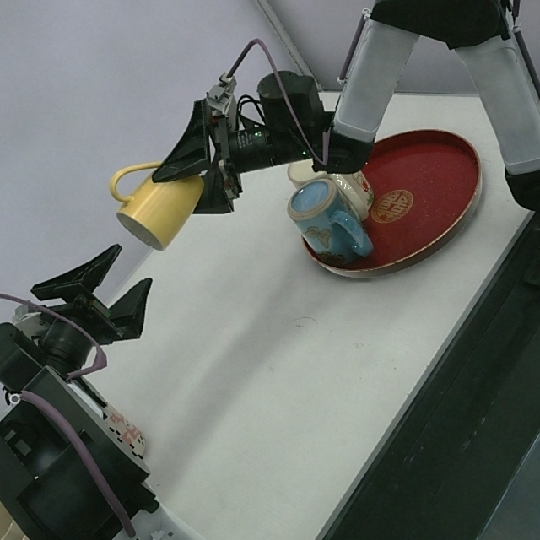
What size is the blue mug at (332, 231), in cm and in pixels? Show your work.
Actual size ~ 13.8 cm
Opposite edges: (302, 185), (351, 260)
Apparent size = sqrt((351 - 302)**2 + (260 - 185)**2) = 90 px
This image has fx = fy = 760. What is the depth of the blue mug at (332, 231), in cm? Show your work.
Distance from the camera = focal length * actual size / apparent size = 760 * 13.8 / 90 = 116.5 cm
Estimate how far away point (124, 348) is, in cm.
135.6
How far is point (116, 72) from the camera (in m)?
1.442
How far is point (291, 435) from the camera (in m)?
1.013
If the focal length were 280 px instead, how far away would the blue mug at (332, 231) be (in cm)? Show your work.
Distance from the camera = focal length * actual size / apparent size = 280 * 13.8 / 90 = 42.9 cm
